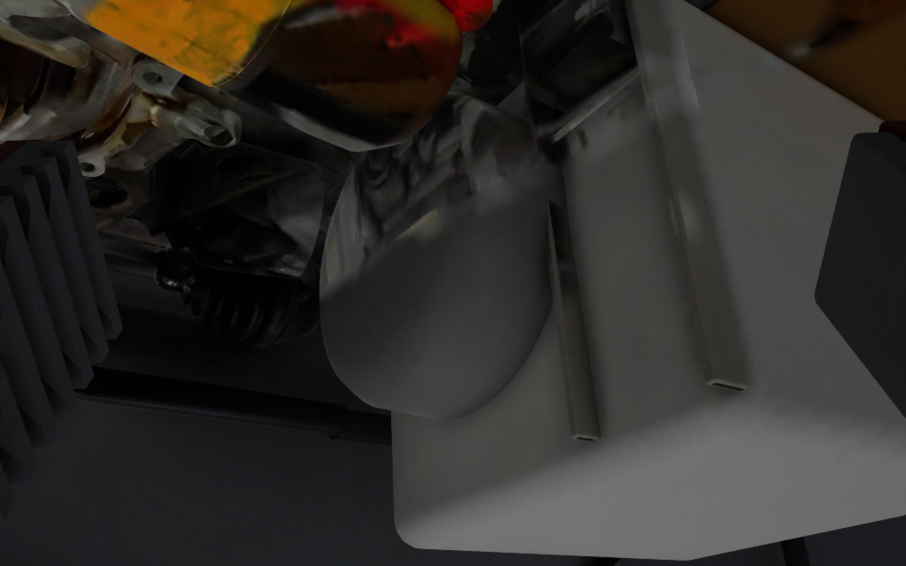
### How far from the tips of my gripper is the spot at (533, 173) in cm? Leave out the unit.
41.6

### After going 70 centimeters forward, am I still short of the spot at (494, 513)? (yes/no)
No

### Estimate depth: the spot at (92, 28). [cm] Leave out the unit.
35.0

### Estimate the left/right move needed to align the gripper with the spot at (92, 28). [cm] Leave out the unit. Count right as positive.
-15.3

### Is the gripper to the left of the spot at (494, 513) in the image? (yes/no)
Yes

### In the hand cam, gripper up or down to aim squarely at the spot at (494, 513)?
down

